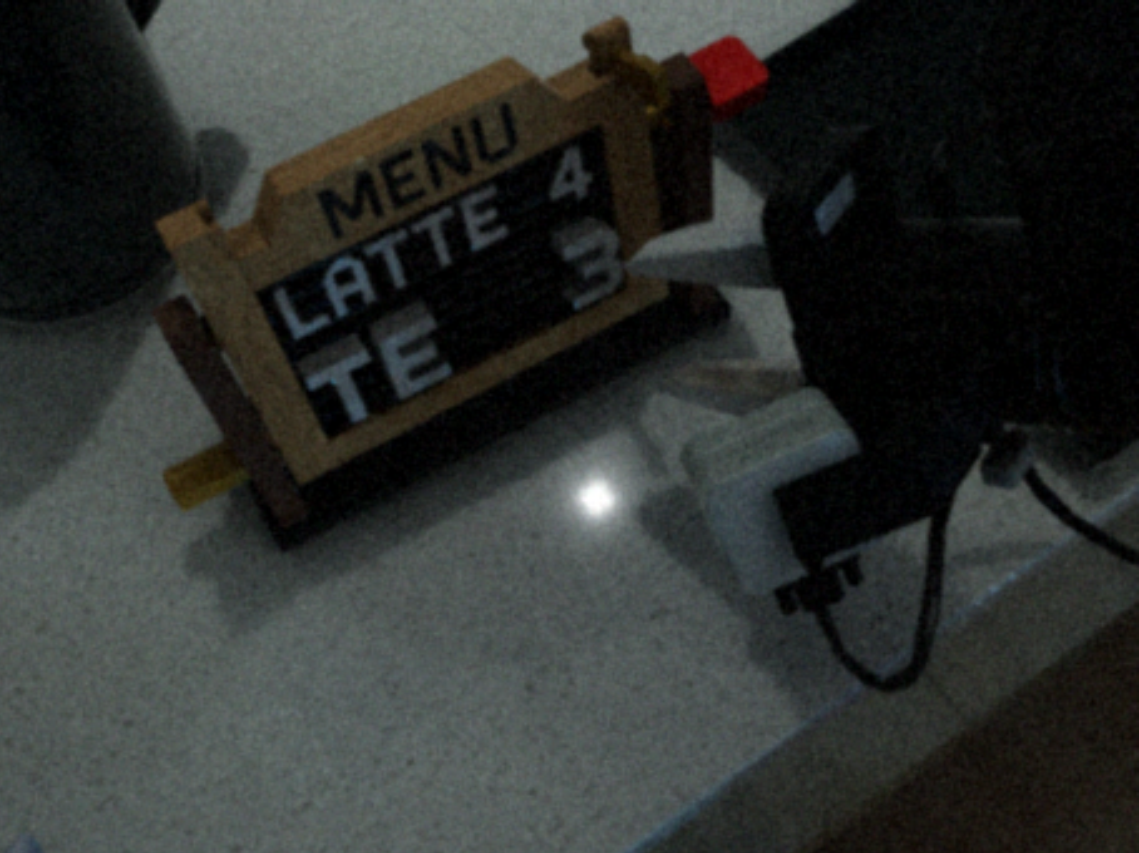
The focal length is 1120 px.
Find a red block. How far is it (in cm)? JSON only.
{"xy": [726, 71], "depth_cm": 40.4}
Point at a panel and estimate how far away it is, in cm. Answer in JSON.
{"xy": [515, 264], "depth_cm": 41.7}
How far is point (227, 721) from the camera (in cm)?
43.1
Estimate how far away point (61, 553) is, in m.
0.469
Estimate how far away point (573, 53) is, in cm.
56.4
